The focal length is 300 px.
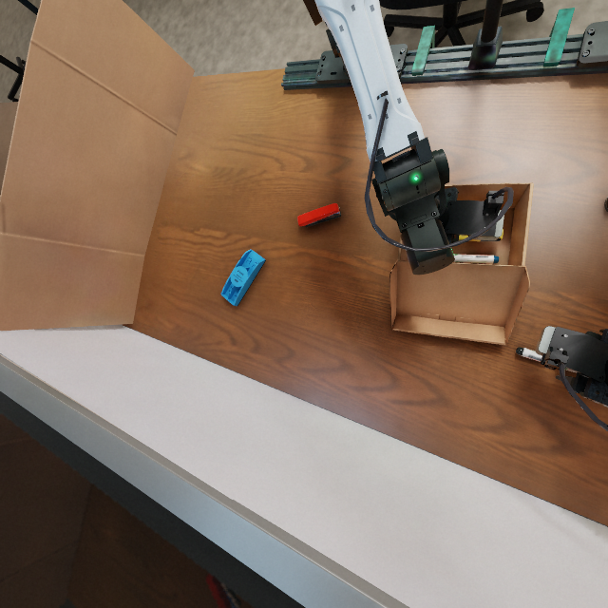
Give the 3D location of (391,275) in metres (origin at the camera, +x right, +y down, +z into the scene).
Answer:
(0.156, -0.050, 0.536)

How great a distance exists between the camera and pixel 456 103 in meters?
0.62

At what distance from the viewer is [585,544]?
0.42 meters

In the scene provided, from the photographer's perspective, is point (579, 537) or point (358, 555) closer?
point (358, 555)

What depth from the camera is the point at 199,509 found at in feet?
1.07

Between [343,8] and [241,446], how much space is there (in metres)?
0.54

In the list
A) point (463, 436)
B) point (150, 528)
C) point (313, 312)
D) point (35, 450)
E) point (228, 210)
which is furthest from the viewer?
point (228, 210)

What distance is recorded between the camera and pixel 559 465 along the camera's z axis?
1.676 ft

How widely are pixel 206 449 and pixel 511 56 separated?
0.87 meters

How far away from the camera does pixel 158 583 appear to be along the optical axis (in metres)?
0.26

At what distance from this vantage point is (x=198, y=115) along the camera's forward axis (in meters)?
0.91

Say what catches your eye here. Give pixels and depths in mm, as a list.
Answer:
- red stapler (328, 214): 674 mm

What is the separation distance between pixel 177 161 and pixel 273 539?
0.98 m

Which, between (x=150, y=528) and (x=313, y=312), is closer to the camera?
(x=150, y=528)

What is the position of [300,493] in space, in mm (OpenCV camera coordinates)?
(-4, 231, 368)

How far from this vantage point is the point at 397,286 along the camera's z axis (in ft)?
1.91

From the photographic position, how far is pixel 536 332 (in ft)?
1.76

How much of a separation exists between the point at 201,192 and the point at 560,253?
855mm
